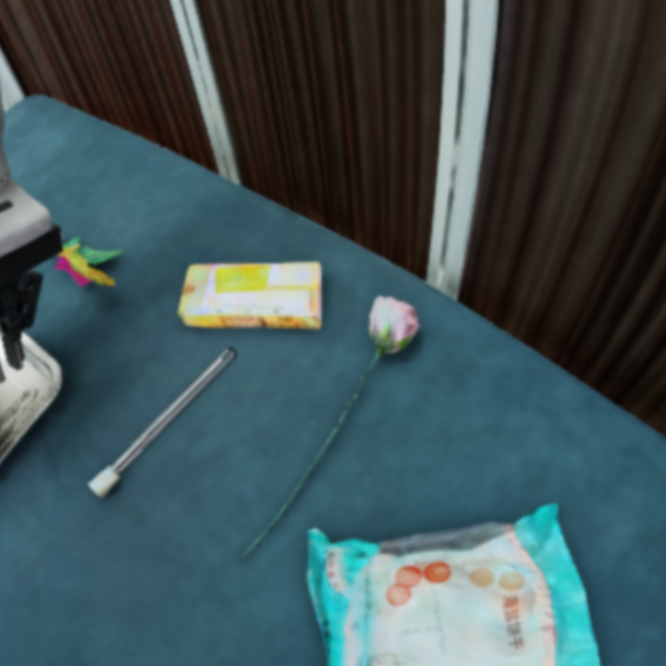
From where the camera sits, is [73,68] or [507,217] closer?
[507,217]

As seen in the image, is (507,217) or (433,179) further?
(433,179)

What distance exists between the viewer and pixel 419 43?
0.465m

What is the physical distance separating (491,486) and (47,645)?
16.90 inches

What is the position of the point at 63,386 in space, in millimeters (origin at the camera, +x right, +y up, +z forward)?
(-291, -58, 531)

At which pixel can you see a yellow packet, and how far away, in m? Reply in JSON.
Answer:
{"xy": [216, 287], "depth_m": 0.561}

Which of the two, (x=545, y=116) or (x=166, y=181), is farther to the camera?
(x=166, y=181)

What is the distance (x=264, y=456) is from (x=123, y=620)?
0.199m

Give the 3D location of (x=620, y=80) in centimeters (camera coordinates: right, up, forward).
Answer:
(24.3, 20.7, 37.2)

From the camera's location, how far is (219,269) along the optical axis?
575 mm

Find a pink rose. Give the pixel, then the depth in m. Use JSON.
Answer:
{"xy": [385, 323], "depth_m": 0.500}

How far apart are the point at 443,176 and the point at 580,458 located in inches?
12.59

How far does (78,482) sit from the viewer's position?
47.1 cm

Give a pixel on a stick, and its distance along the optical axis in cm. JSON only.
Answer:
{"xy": [156, 424], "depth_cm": 48.4}

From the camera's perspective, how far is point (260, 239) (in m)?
0.622

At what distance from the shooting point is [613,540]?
16.27 inches

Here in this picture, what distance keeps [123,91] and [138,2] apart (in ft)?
0.665

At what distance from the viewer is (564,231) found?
532 millimetres

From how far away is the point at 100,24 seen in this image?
0.728m

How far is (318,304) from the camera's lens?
0.549 meters
